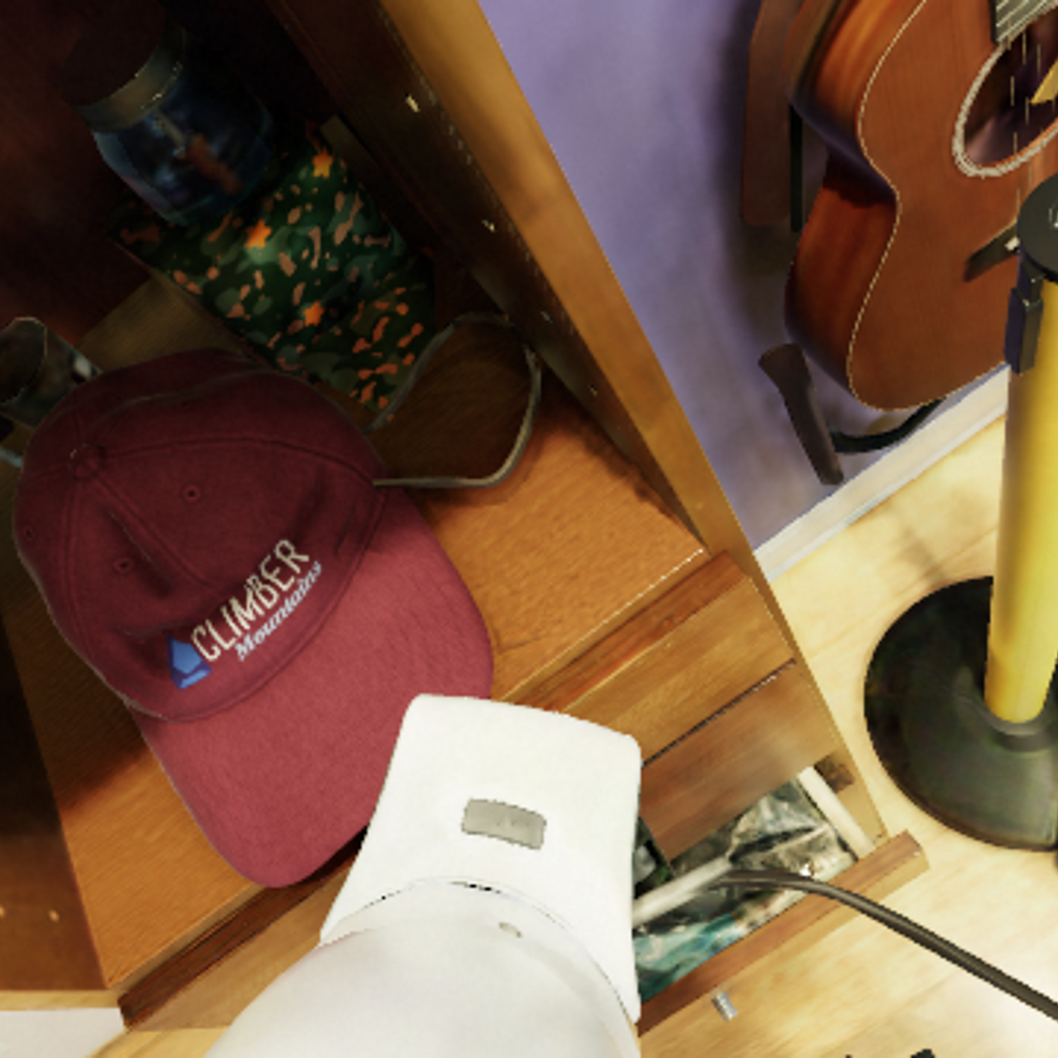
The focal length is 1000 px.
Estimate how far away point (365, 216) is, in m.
0.502
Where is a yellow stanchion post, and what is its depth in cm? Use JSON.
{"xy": [1003, 739], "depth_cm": 124.5}
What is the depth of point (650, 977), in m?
0.725
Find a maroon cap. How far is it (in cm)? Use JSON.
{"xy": [265, 636], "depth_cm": 42.6}
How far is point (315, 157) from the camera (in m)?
0.465
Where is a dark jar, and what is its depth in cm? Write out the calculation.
Location: (198, 104)
Endpoints: (111, 167), (222, 56)
Size in the image = √((222 − 111)² + (167 − 56)²) = 157 px
Real size ≈ 6.9 cm
Distance = focal length × real size ÷ size in the image = 1000 × 6.9 ÷ 157 = 43.9 cm
